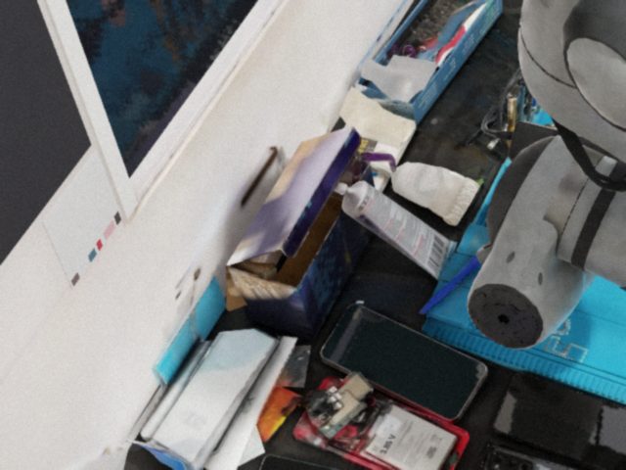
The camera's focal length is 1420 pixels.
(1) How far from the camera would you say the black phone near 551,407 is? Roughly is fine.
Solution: Looks like 1.4 m.
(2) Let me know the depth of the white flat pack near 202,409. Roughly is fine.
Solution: The depth is 1.4 m.
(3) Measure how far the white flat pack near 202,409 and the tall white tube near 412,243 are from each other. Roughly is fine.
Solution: Estimated: 0.3 m.
